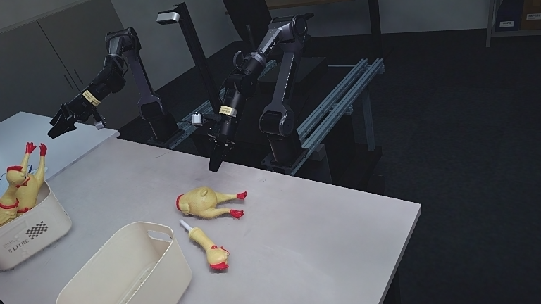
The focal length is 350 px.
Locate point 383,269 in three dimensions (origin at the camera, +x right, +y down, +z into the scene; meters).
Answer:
(0.239, 0.249, 0.745)

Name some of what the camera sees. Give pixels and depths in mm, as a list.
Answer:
- yellow rubber chicken (202, 198): 999 mm

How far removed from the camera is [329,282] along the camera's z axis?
0.753m

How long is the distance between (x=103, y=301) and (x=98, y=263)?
3.57 inches

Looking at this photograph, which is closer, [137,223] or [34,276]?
[137,223]

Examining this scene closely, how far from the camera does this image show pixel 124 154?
1494 mm

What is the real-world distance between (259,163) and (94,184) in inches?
25.50

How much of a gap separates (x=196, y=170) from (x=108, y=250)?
0.472 metres

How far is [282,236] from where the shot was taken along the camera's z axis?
2.932 feet

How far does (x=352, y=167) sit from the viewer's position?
182.7 cm

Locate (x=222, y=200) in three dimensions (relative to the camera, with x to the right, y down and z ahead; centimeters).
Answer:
(-14.1, 14.5, 104.3)

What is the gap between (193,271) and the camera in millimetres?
872

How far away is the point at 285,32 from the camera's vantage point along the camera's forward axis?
3.204ft

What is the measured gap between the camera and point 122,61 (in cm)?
113.7

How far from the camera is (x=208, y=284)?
2.721 ft

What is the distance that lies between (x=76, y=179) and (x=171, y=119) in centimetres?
45.0

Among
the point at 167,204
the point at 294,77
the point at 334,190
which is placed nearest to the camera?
the point at 334,190

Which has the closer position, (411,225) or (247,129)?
(411,225)
